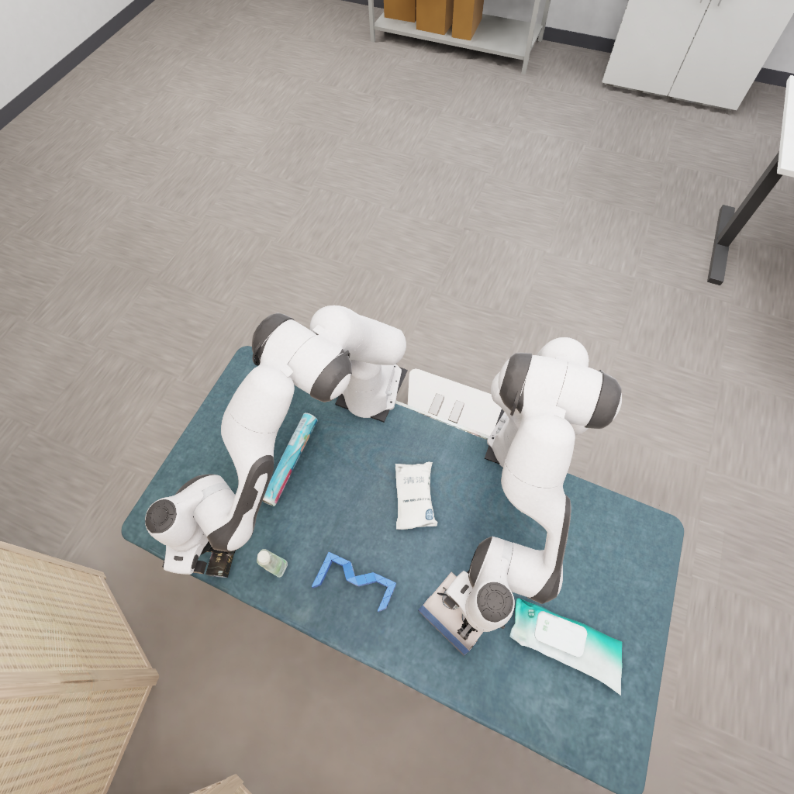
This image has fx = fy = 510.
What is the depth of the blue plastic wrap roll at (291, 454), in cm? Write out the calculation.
Real span ≈ 29.9 cm
Endpoints: (267, 503), (311, 414)
Span in the image = √((311 − 267)² + (503 − 414)²) = 99 px
Distance from the camera = focal length × real span ÷ span in the image = 510 × 29.9 ÷ 99 = 154.0 cm
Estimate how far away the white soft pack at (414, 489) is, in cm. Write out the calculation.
Real span ≈ 18.4 cm
Endpoints: (413, 464), (416, 527)
Span in the image = √((416 − 413)² + (527 − 464)²) = 63 px
Distance from the camera = focal length × real span ÷ span in the image = 510 × 18.4 ÷ 63 = 149.0 cm
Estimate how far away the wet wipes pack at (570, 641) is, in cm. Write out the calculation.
Real span ≈ 11.0 cm
Endpoints: (561, 662), (580, 622)
Span in the image = √((580 − 561)² + (662 − 622)²) = 44 px
Distance from the camera = focal length × real span ÷ span in the image = 510 × 11.0 ÷ 44 = 127.5 cm
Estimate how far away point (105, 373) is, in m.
2.595
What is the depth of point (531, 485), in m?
0.894
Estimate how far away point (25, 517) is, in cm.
225.5
